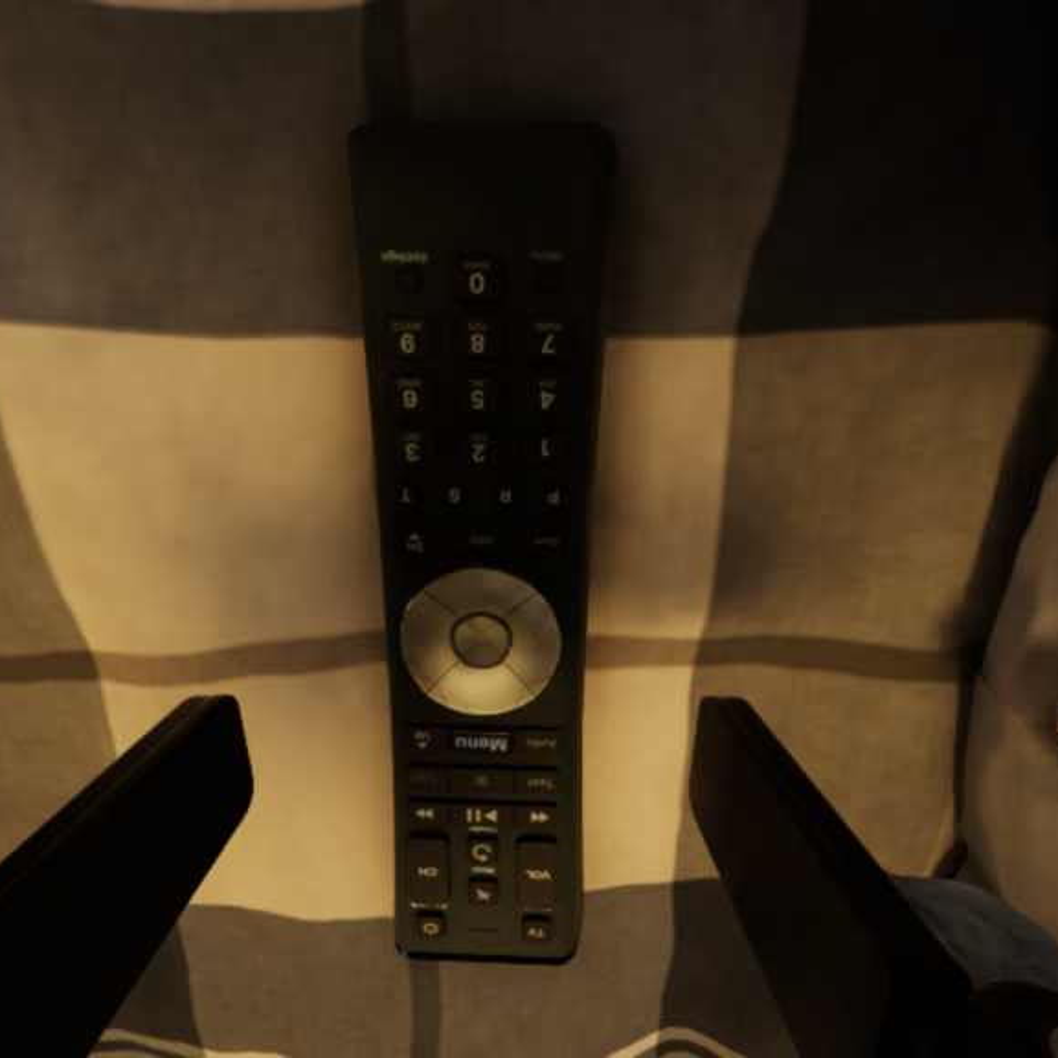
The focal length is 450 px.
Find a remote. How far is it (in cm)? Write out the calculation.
Pixel: (474, 664)
Opposite edges: (482, 121), (482, 962)
Size in pixels = 962 - 121 = 841 px
Actual size ~ 18.2 cm
Depth = focal length * actual size / size in pixels = 450 * 18.2 / 841 = 9.7 cm
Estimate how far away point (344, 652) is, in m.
0.12
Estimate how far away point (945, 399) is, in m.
0.10
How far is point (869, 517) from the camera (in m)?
0.10
